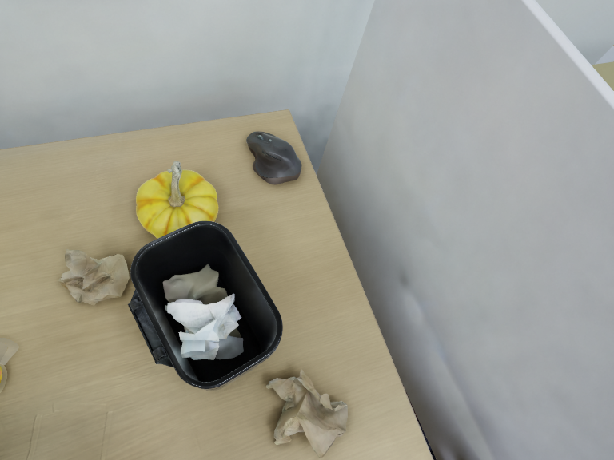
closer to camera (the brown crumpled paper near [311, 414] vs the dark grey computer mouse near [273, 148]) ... the brown crumpled paper
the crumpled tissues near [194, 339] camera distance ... 494 mm
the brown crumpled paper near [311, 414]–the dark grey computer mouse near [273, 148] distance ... 446 mm
